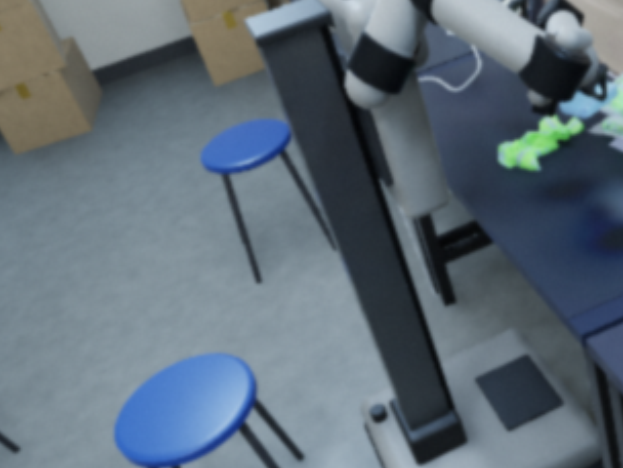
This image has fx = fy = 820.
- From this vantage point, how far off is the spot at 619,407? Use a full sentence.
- The camera is separated from the spot at 619,407 by 1.22 m.
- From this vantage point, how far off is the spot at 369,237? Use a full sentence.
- The camera is separated from the spot at 369,237 by 1.56 m.
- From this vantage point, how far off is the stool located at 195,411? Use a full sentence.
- The camera is separated from the stool located at 195,411 by 1.86 m.
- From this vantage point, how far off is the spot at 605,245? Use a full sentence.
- The camera is separated from the spot at 605,245 by 1.39 m.
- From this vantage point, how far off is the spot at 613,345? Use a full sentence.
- The camera is separated from the spot at 613,345 by 1.20 m.
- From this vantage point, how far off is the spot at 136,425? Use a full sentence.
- The camera is separated from the spot at 136,425 by 1.89 m.
